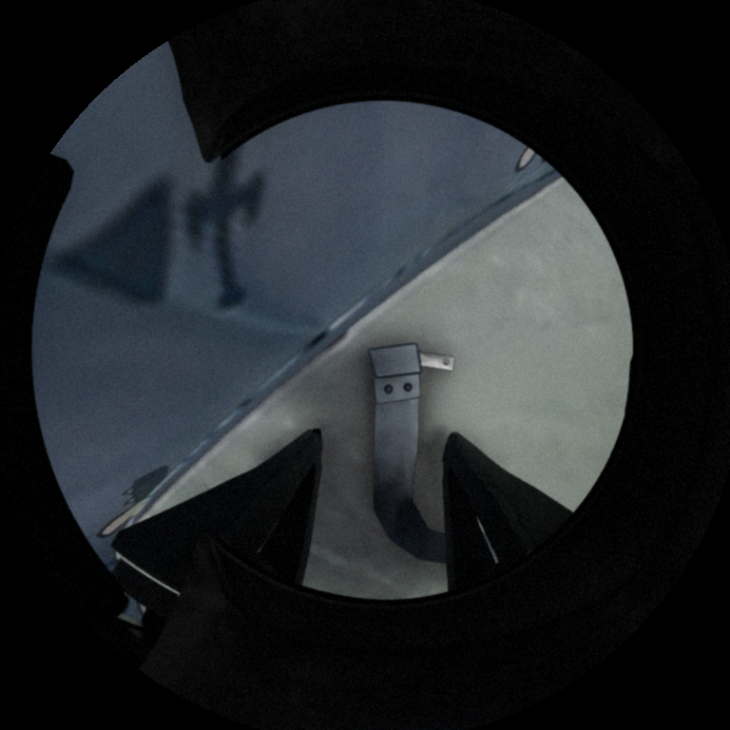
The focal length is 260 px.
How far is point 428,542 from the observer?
0.327ft

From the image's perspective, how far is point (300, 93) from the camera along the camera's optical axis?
0.030 ft

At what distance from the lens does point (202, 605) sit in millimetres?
9

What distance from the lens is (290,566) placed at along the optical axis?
0.220 feet

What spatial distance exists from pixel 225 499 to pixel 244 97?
66mm

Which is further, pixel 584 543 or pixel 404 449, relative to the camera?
pixel 404 449

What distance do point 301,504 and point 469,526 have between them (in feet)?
0.196

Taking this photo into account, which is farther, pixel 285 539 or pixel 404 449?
pixel 404 449

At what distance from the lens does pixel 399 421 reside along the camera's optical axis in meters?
0.108

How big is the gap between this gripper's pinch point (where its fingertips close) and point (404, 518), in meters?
0.039

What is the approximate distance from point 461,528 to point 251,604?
0.085 metres

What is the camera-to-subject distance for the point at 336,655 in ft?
0.035

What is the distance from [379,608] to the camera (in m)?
0.011

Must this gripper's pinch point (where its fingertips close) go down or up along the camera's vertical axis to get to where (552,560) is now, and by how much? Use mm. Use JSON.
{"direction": "up", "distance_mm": 20}

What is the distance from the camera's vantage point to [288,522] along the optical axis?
0.256 feet

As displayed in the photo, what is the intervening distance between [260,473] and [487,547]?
7.8cm

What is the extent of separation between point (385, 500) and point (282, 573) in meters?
0.055

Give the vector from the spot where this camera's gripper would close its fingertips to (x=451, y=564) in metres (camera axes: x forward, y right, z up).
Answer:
(-0.033, 0.022, -0.036)

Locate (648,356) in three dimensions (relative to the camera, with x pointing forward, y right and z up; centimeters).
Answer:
(0.9, 1.7, 0.0)

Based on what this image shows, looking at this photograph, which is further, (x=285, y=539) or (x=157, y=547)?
(x=285, y=539)

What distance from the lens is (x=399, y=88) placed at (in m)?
0.009

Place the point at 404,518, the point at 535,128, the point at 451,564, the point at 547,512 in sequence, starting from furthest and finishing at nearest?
the point at 404,518 > the point at 451,564 > the point at 547,512 > the point at 535,128

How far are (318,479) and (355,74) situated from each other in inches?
4.29

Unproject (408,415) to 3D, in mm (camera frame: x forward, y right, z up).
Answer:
(108, 18, -22)

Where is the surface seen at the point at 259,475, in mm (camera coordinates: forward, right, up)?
(60, -27, -29)

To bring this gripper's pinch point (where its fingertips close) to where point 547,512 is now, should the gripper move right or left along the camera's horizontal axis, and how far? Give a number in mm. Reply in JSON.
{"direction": "right", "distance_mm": 32}

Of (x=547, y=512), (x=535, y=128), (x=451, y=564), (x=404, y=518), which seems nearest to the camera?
(x=535, y=128)
